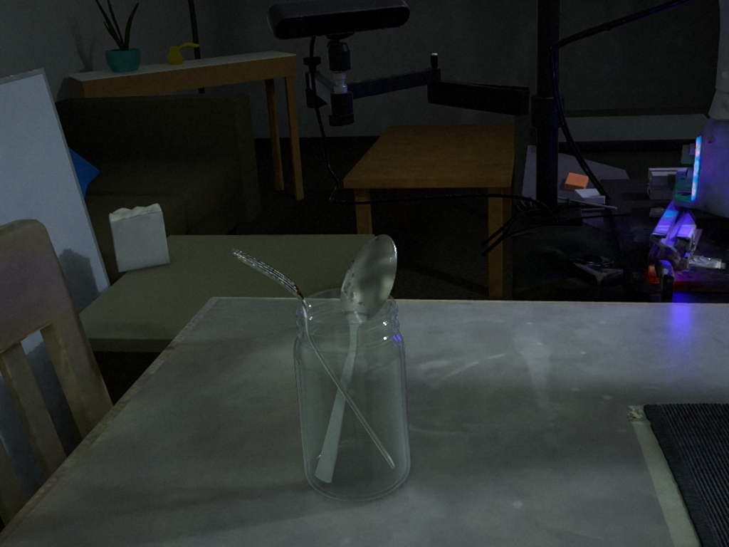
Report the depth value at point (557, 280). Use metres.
0.992 meters
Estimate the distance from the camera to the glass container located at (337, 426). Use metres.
0.551 meters
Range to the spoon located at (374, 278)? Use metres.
0.567 meters
